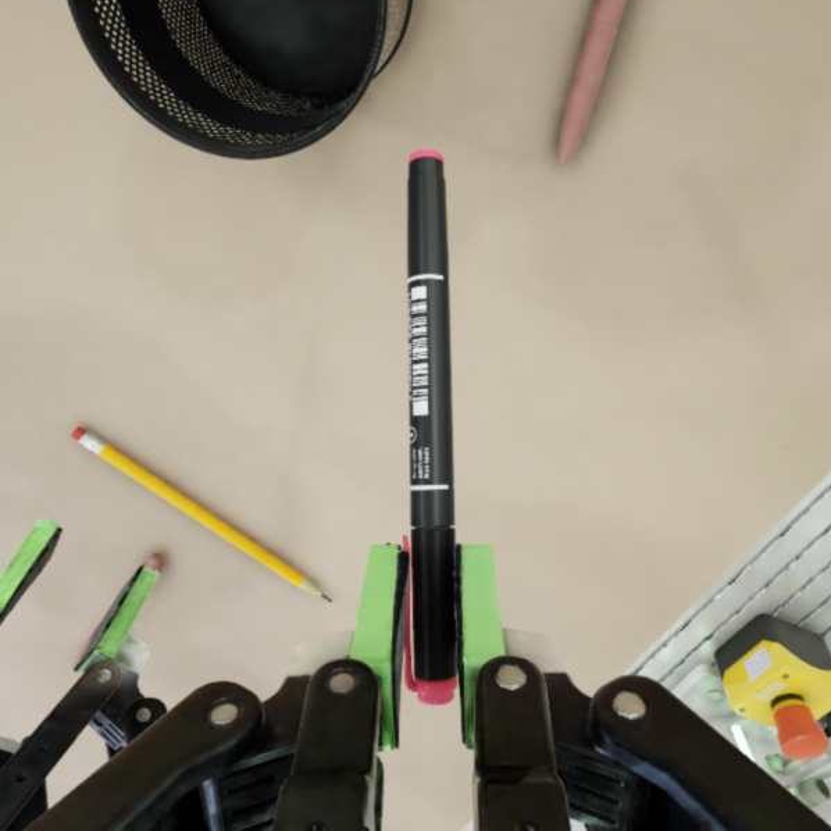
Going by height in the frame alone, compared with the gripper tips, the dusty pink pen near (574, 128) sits higher.
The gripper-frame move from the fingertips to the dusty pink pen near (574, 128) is 55 millimetres to the right, 98 millimetres up and 158 millimetres forward.
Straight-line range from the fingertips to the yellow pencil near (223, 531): 275 millimetres.
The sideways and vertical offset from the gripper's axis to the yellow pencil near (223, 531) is 126 millimetres to the left and 124 millimetres down.
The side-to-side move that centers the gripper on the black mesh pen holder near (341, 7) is 36 millimetres to the left.
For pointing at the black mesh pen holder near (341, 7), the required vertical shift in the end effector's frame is up.
